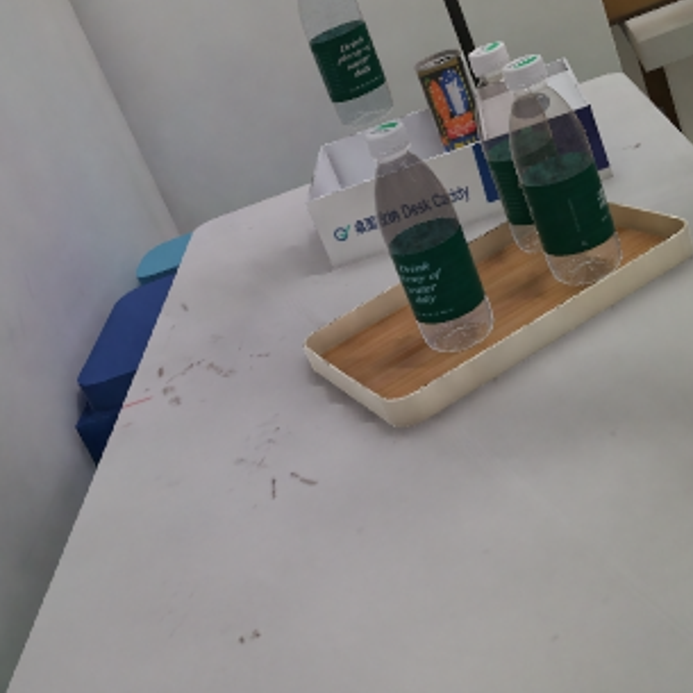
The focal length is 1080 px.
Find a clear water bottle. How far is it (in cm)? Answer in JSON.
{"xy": [539, 121], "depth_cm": 83.6}
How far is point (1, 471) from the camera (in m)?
1.078
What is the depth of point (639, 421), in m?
0.703
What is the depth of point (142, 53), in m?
1.792
